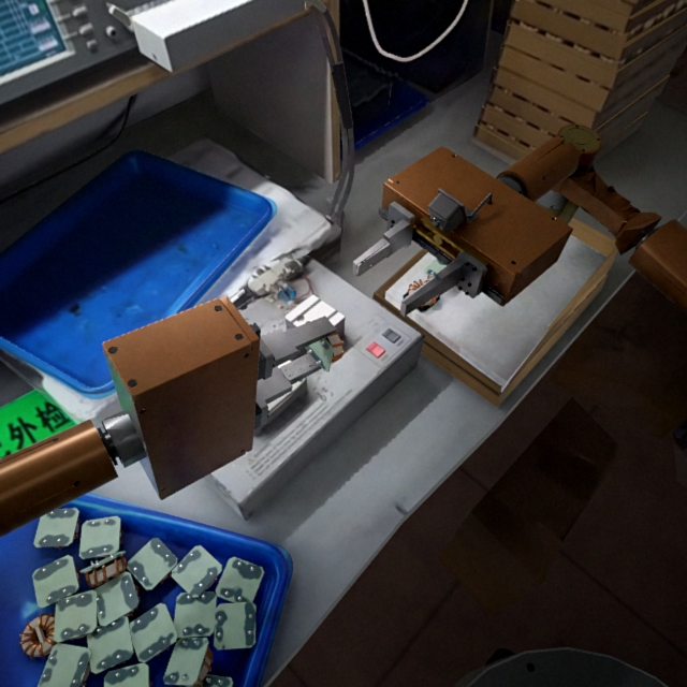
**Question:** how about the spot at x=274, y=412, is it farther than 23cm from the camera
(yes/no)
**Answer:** yes

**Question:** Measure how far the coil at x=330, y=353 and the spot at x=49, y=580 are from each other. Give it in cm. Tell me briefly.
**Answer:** The distance from the coil at x=330, y=353 to the spot at x=49, y=580 is 34.2cm.

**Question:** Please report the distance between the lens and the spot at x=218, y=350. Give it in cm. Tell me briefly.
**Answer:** The estimated depth of the spot at x=218, y=350 from the camera is 32.4cm.

